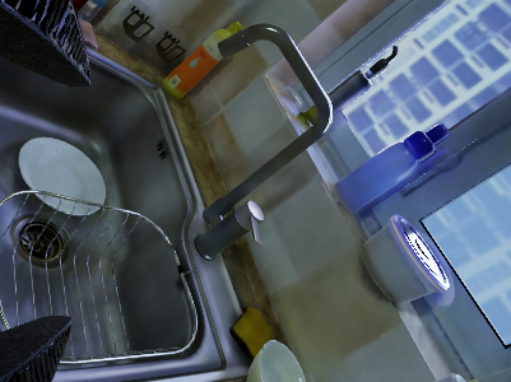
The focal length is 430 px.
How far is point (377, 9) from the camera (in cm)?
96.8
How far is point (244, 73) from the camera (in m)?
1.041
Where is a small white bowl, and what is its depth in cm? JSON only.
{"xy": [273, 369], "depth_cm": 68.9}
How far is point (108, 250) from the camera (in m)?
0.886
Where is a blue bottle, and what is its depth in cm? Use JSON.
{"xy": [374, 169], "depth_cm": 78.1}
